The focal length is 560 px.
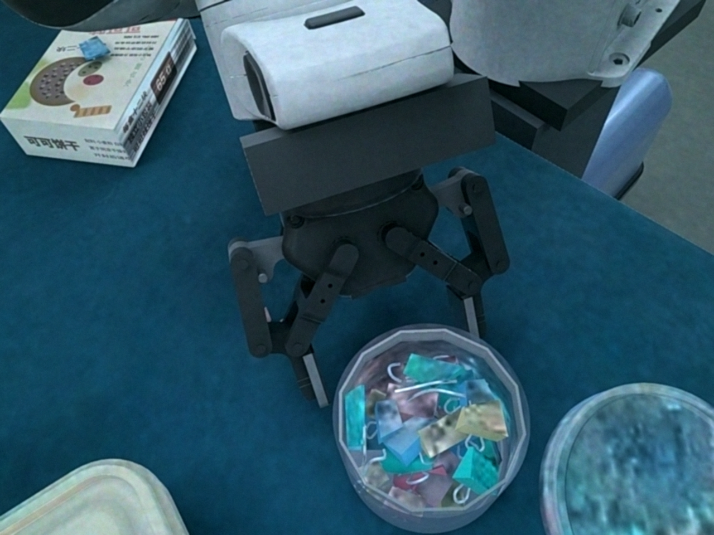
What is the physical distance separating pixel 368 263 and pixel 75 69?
34.1cm

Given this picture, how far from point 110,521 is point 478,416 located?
0.605 feet

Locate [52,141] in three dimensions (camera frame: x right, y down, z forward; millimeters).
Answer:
(-247, -102, 457)

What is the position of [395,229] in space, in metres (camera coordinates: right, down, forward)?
(0.019, -0.019, 0.277)

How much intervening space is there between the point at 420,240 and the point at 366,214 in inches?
1.20

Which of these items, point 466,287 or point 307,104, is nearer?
point 307,104

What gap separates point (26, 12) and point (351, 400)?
0.771ft

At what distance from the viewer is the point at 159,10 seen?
26.8 centimetres

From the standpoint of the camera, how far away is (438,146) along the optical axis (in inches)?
8.10

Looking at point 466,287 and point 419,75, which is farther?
point 466,287

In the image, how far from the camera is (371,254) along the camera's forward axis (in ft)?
0.945

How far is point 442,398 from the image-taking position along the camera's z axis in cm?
31.7

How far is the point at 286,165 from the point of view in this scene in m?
0.195

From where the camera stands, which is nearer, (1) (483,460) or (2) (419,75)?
(2) (419,75)

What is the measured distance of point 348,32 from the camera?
0.614 feet

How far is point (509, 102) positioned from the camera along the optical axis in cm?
47.9

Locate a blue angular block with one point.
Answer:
[389,424]

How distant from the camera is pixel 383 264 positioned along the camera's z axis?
0.292m
